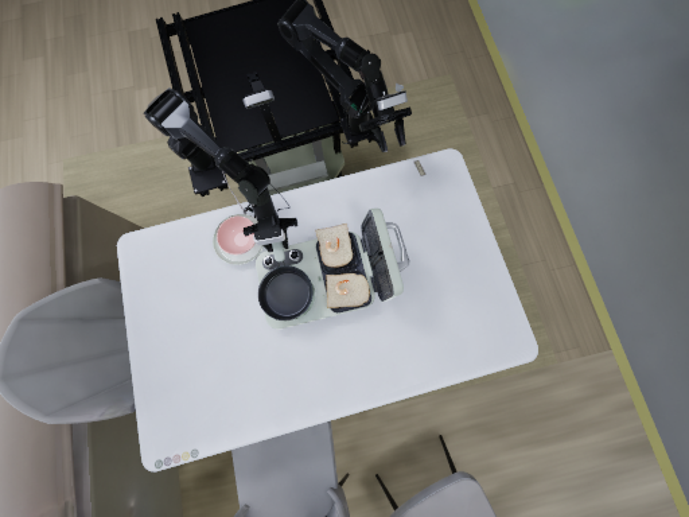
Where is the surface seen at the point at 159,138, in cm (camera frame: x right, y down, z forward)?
(-120.7, -78.5, 202.6)

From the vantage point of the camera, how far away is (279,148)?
1202 mm

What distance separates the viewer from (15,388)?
862 millimetres

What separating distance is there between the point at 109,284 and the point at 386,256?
1003mm

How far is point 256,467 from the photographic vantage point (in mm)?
1166

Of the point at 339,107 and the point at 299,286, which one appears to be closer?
the point at 299,286

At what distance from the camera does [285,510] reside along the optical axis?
1134mm

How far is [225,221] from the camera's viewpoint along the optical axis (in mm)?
1032

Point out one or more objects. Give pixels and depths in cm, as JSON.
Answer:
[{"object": "black round frying pan", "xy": [292, 299], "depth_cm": 94.4}, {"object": "bread slice", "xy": [327, 257], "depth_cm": 98.6}, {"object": "chair", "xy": [456, 488], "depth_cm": 114.3}]

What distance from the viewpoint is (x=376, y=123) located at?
2.929 ft

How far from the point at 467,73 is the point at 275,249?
6.463 ft

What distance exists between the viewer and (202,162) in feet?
3.57

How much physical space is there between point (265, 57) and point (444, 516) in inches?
74.66

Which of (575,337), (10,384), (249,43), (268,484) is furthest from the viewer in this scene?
(575,337)

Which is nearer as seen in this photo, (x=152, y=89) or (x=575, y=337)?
(x=575, y=337)

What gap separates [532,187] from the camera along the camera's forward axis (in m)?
1.90

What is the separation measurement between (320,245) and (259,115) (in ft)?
2.06

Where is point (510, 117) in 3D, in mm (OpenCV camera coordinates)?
(1072, -907, 2004)
